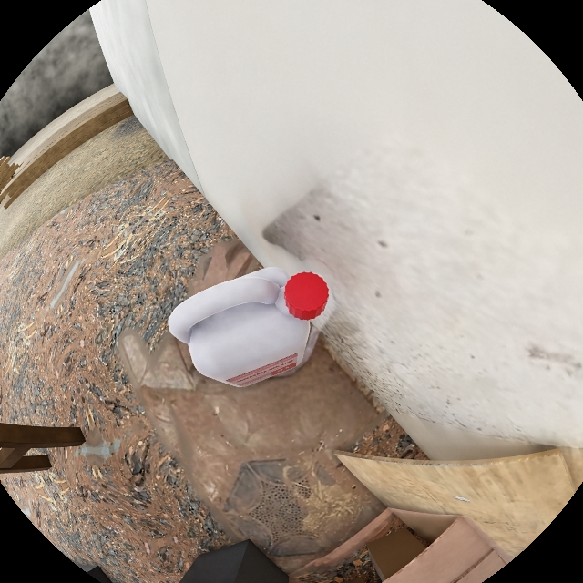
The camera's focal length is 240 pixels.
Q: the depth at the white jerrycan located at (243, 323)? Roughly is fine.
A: 0.24 m
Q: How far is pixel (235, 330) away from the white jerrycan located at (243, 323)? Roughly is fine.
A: 0.01 m
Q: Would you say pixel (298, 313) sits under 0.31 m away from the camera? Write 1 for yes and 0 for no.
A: 1
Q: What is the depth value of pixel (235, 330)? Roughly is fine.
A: 0.24 m
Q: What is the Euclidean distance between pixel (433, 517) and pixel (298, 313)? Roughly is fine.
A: 0.42 m
